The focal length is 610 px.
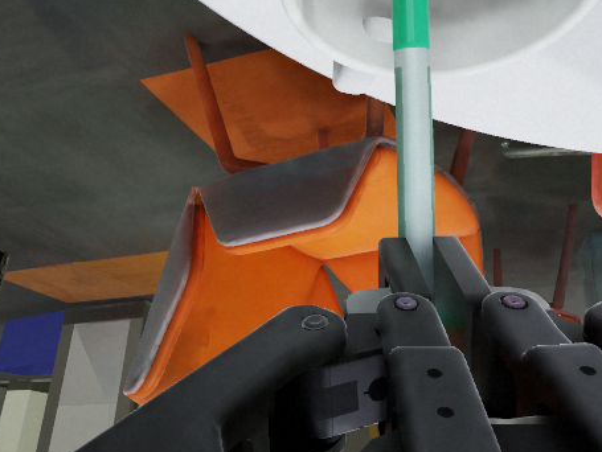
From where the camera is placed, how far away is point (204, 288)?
133.0 centimetres

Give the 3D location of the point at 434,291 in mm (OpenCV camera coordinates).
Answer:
(36, 16, 167)

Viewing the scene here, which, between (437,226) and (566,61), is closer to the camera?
(566,61)

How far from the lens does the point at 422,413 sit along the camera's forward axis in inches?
3.48

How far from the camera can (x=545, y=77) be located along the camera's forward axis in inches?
13.86

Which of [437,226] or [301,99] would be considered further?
[301,99]

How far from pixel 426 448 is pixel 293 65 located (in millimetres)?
1539

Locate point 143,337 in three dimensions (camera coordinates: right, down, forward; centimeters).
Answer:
(-31.1, 21.0, 125.5)

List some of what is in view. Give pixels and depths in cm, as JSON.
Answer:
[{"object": "green marker", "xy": [418, 78], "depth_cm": 16.0}]

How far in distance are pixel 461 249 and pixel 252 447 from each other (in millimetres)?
77

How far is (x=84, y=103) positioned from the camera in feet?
5.734

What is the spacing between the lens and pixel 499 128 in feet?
1.342

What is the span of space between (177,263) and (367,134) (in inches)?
17.74

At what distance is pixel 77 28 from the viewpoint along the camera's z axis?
4.684 feet

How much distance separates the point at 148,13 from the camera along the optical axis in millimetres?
1373

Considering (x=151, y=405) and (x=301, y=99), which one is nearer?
(x=151, y=405)

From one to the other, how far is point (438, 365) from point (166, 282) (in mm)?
1187

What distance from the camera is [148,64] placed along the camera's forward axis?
1559 mm
